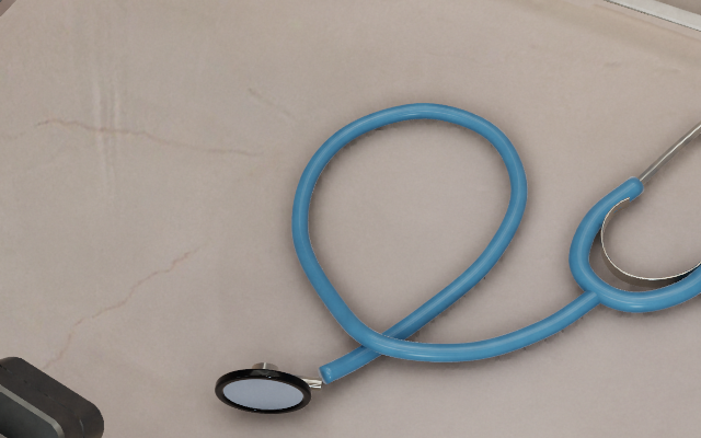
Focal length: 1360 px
Point (561, 315) lies at a distance from the blue stethoscope @ (273, 389) of about 136 mm.
From the look of it, point (561, 315) is 616 mm from the camera.
Of the blue stethoscope @ (273, 389) and point (604, 72), the one in front from the camera's view is the blue stethoscope @ (273, 389).
Point (426, 300) sits 638 mm from the camera.
Between point (236, 33) and point (13, 417), the one lying at greater depth is point (236, 33).
Straight-line distance, point (426, 300) to point (604, 72): 167 mm.
